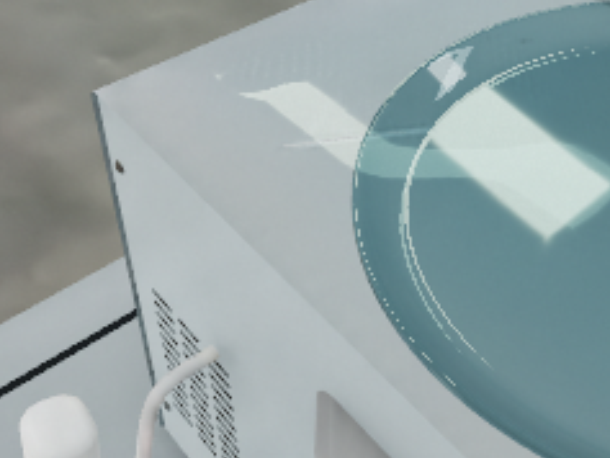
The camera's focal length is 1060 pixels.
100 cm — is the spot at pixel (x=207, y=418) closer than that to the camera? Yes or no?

yes

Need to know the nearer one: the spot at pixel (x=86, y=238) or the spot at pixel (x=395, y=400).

the spot at pixel (x=395, y=400)

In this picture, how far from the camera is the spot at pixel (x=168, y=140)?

~42.1 cm

